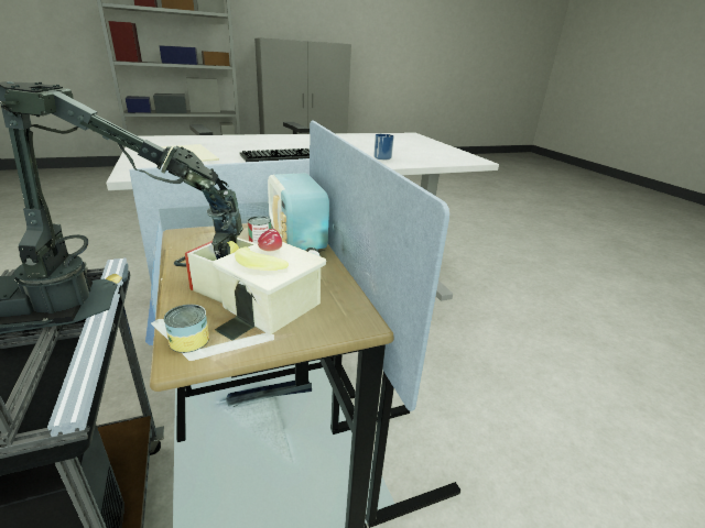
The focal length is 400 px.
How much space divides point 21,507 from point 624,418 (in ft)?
5.615

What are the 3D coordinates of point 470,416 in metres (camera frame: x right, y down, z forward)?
(0.418, 0.539, 1.404)

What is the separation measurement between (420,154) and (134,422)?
1.496 m

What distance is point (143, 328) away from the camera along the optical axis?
1740mm

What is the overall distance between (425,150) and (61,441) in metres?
1.753

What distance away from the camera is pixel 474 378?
5.153 feet

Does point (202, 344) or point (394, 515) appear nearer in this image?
point (202, 344)

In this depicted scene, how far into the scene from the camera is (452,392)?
1.502m

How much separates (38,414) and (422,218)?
631mm

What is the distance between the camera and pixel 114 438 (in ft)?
3.494

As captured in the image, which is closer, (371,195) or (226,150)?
(371,195)

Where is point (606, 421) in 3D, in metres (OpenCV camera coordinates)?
(0.904, 0.563, 1.414)

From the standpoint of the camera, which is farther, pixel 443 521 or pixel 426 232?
pixel 443 521

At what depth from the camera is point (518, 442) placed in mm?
1317

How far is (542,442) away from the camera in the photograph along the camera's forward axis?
1.322 metres

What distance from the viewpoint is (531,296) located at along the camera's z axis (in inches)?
84.80

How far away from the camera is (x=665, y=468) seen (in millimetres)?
1261
